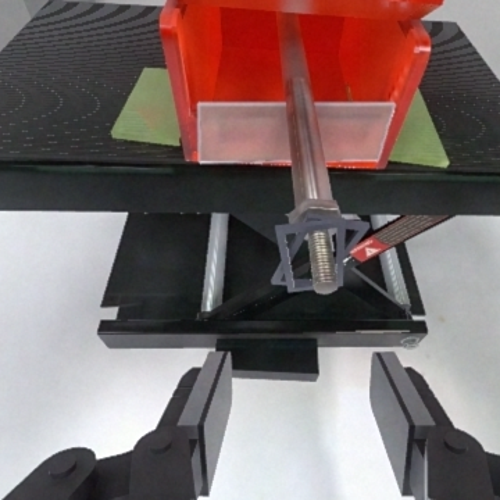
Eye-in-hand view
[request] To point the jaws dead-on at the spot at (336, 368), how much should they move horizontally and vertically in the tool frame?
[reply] Right by 5.2 cm / down by 17.0 cm
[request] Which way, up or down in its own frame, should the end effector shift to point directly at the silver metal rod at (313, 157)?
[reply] Up
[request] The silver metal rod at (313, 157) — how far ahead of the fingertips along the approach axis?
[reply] Approximately 2.7 cm
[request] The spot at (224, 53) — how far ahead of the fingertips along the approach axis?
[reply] Approximately 20.7 cm
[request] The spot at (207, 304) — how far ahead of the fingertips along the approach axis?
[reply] Approximately 28.6 cm
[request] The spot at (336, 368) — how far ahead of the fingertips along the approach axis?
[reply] Approximately 26.8 cm
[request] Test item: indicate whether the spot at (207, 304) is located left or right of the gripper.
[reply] Left
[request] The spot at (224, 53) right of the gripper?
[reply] No
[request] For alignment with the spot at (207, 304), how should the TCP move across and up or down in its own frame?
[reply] Left by 10.0 cm / down by 9.7 cm
